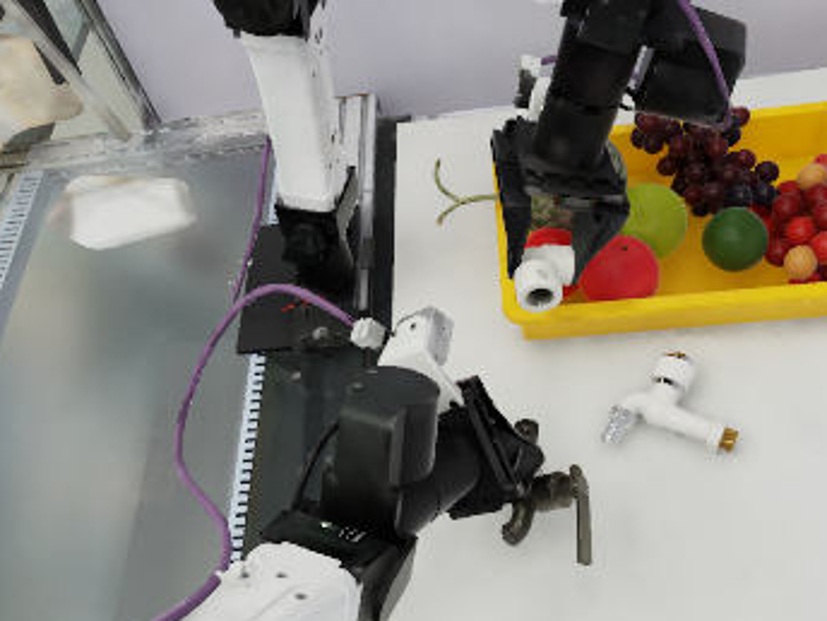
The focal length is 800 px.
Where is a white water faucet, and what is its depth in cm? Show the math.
Pixel: (671, 364)
Edges: (669, 428), (672, 351)
Size in pixels = sqrt((672 - 669)^2 + (428 - 351)^2) = 77 px
Real size: about 7.2 cm
Depth = focal length * real size / size in pixels = 800 * 7.2 / 77 = 74.8 cm
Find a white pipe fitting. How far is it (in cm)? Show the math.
Pixel: (532, 285)
Edges: (544, 245), (544, 310)
Size in pixels = 310 - 245 = 65 px
Real size: about 5.5 cm
Depth = focal length * real size / size in pixels = 800 * 5.5 / 65 = 67.7 cm
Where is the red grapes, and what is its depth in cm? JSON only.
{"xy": [801, 198], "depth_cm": 76.9}
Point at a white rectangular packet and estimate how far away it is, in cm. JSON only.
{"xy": [116, 198], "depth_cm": 101.4}
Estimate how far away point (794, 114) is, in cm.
84.2
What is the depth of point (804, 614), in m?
0.630
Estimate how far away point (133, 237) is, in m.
0.971
